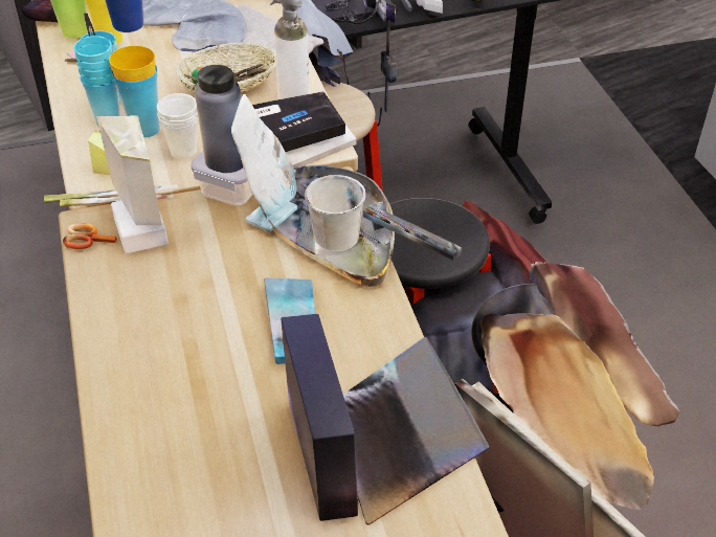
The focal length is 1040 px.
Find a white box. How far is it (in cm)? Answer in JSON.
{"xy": [129, 172], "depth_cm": 185.3}
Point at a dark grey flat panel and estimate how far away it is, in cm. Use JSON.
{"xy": [417, 442], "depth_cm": 166.7}
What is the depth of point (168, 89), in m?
2.335
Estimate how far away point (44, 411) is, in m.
2.914
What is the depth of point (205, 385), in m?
1.741
